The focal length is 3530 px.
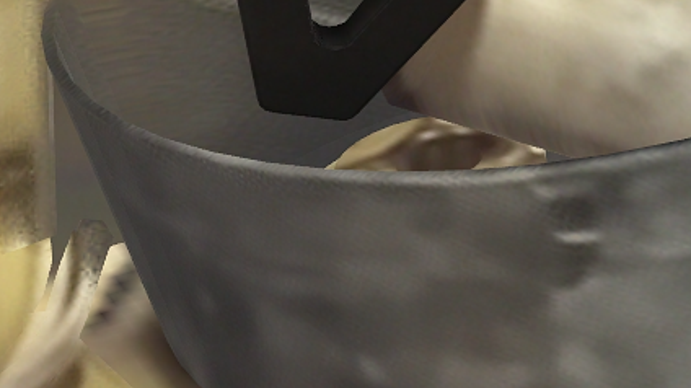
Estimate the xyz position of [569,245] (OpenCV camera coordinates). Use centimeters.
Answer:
(3.1, 0.7, 48.9)

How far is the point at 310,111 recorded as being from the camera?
0.52 metres

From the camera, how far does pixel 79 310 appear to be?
69.2 cm

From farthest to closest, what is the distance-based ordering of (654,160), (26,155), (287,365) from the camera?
(26,155), (287,365), (654,160)

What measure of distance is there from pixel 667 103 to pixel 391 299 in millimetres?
70

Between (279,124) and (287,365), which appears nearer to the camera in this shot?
(287,365)

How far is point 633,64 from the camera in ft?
1.78

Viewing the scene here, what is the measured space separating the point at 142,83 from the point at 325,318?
3.61 inches

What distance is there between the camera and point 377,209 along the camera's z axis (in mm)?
490

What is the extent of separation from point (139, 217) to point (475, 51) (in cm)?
5.7

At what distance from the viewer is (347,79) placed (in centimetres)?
51.2

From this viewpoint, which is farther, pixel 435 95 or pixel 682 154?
pixel 435 95

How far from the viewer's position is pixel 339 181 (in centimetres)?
48.9

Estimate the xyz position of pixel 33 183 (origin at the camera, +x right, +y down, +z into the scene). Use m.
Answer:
(-0.054, -0.002, 0.608)

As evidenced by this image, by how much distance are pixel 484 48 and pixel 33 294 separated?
18.1cm

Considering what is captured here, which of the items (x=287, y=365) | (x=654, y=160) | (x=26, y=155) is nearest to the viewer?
(x=654, y=160)

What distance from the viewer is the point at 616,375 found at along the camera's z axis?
0.50 m

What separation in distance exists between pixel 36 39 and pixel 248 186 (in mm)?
149

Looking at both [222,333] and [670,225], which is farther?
[222,333]

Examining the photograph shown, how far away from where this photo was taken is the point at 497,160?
55.9 cm

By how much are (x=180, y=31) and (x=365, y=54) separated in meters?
0.10

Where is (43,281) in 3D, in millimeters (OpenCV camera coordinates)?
(-60, 17, 700)

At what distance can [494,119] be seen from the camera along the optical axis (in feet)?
1.79
